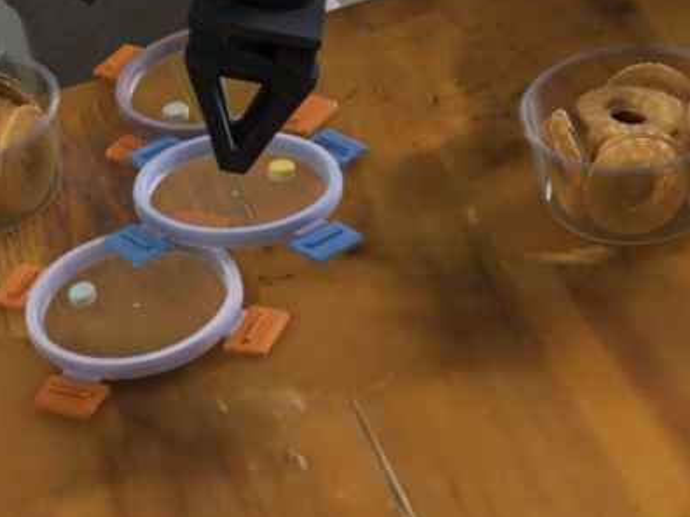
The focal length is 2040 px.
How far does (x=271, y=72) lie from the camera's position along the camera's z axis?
1009 millimetres

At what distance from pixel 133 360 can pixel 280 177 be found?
0.554 ft

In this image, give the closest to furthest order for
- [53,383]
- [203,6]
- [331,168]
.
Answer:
[203,6] < [53,383] < [331,168]

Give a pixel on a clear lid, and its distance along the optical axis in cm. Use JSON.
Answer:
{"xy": [234, 206], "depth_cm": 114.4}

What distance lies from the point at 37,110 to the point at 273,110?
0.714 ft

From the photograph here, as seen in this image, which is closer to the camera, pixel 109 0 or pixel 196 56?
pixel 196 56

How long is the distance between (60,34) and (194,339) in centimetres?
46.7

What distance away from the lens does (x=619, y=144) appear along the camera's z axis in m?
1.074

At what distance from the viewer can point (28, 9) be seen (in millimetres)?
1442

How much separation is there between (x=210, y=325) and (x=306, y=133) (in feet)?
0.621

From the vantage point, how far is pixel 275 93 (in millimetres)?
1068

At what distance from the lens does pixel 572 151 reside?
1083 mm

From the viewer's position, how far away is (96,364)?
1056 mm

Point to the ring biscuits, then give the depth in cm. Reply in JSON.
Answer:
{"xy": [669, 123], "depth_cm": 110.1}

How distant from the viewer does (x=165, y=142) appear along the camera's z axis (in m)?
1.208

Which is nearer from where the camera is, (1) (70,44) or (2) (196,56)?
(2) (196,56)

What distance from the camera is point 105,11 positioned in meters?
1.467

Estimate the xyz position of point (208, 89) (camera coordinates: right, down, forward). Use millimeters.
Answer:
(-68, -85, 1022)

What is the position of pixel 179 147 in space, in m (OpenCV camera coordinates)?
(-0.097, -0.065, 1.189)
